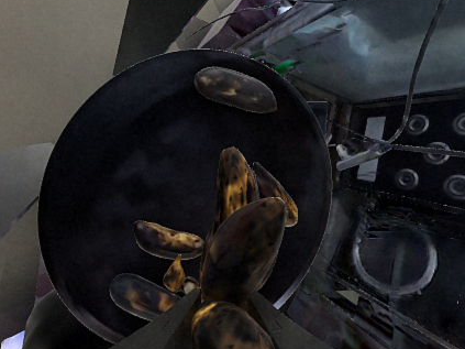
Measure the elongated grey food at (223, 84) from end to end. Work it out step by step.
Physical span ≈ 8.8 cm
Endpoints: (194, 76), (275, 101)
Span in the image = √((275 − 194)² + (101 − 76)²) = 85 px
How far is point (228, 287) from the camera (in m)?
0.107
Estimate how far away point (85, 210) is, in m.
0.220
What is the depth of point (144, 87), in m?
0.229
